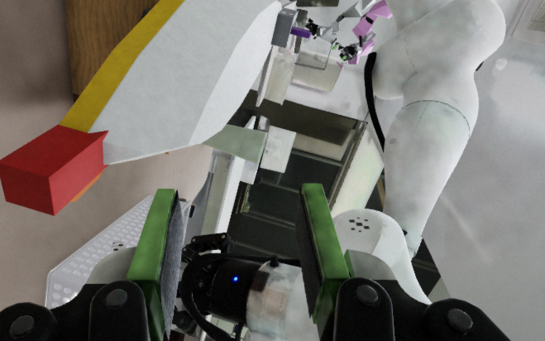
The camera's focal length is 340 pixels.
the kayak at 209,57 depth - 0.224 meters.
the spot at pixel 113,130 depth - 0.162 meters.
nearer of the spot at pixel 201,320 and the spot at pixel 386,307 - The spot at pixel 386,307.
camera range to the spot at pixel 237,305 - 0.387 meters.
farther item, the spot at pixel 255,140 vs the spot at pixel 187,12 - The spot at pixel 255,140.
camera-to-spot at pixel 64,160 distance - 0.133 meters.
